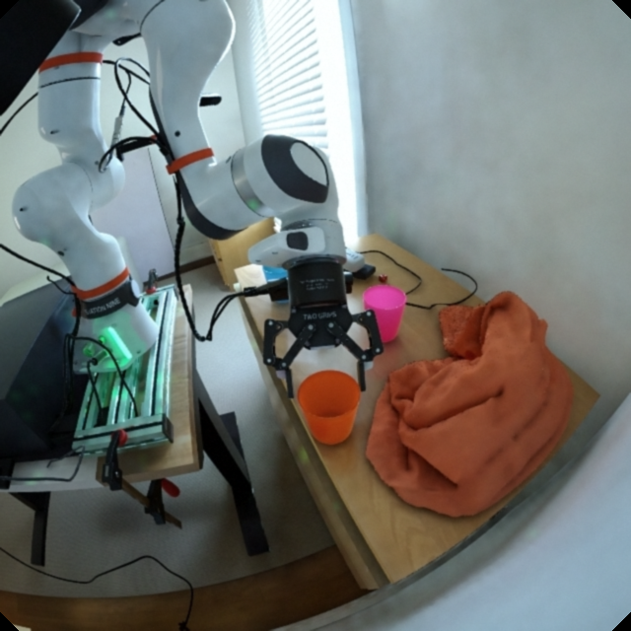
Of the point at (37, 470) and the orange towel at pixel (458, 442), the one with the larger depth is the point at (37, 470).
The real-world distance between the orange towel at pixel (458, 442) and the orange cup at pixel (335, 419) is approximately 14.5 cm.
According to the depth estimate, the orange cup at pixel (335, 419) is 32.4 cm from the camera.
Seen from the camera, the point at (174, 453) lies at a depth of 40.6 cm.
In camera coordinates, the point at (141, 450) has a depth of 40.6 cm.
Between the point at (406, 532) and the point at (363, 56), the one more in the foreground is the point at (406, 532).
